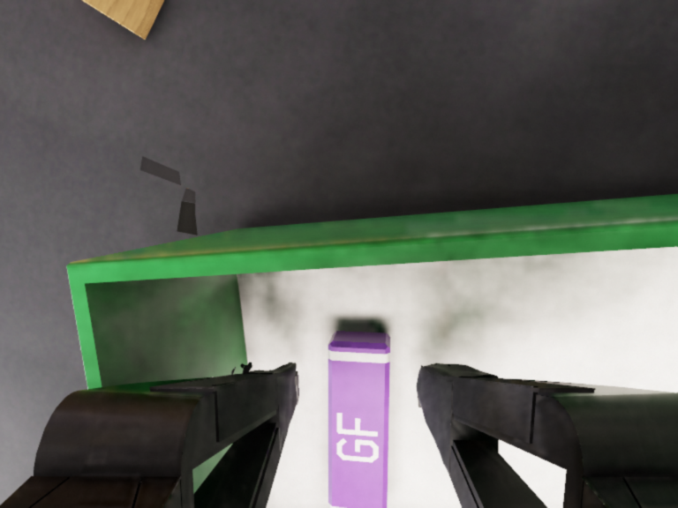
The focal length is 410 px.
Q: Report the depth difference of the point at (153,14) with respect to the point at (48,489). Use a full sentence.
A: Relative to the point at (48,489), the point at (153,14) is further back by 3.8 inches.
Q: Need to know how much deeper the bar at (354,365) is than the point at (355,252). Use a full sentence.
A: The bar at (354,365) is farther from the camera than the point at (355,252) by 2.5 inches.
Q: what is distance of the point at (306,58) to the camera
Use a full sentence.
A: The picture puts the point at (306,58) at a depth of 5.7 inches.
